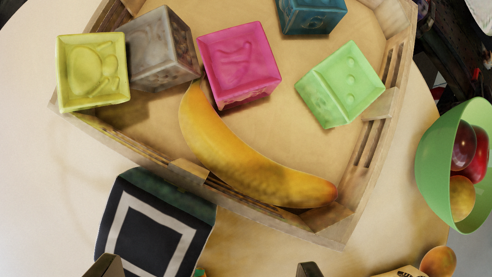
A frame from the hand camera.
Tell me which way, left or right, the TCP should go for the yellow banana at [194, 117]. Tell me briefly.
Left.

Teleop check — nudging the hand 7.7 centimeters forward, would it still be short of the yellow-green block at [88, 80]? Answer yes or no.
No

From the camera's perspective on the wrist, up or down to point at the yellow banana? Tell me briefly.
In the picture, up.

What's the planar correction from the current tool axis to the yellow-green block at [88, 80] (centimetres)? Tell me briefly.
8.9 centimeters left and 9.3 centimeters up should do it.

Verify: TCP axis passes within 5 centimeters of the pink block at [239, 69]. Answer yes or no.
No

